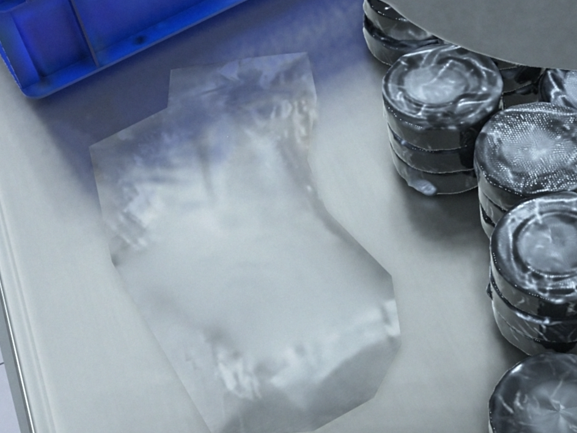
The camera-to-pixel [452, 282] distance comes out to 76.8 centimeters.
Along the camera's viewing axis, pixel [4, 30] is 87.7 centimeters out.
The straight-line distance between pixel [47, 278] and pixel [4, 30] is 18.5 centimeters.
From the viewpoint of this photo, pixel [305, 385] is 73.4 centimeters away.
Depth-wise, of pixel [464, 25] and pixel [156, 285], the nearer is pixel [464, 25].
